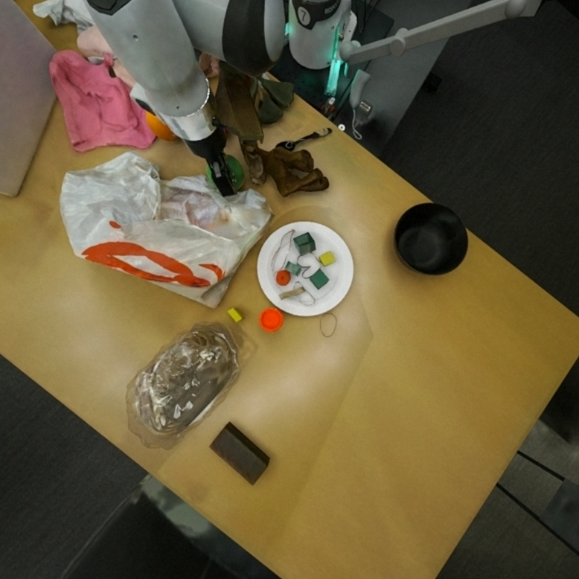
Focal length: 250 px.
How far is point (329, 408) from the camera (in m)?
0.587
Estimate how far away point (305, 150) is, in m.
0.599
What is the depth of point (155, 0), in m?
0.253
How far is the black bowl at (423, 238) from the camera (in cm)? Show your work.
Physical span ≈ 16.9 cm
Edges: (430, 202), (430, 276)
Apparent span = 276 − 202 = 74 px
Depth = focal length × physical span / apparent span = 250 × 16.9 / 74 = 57.1 cm
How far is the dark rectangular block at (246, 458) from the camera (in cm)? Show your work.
Physical span ≈ 12.5 cm
Edges: (218, 433), (262, 472)
Apparent span = √((262 − 218)² + (472 − 433)²) = 59 px
Depth = focal length × physical span / apparent span = 250 × 12.5 / 59 = 53.0 cm
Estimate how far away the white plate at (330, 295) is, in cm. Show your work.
Physical span ≈ 22.5 cm
Edges: (257, 268), (353, 268)
Apparent span = 353 − 257 = 96 px
Depth = focal length × physical span / apparent span = 250 × 22.5 / 96 = 58.6 cm
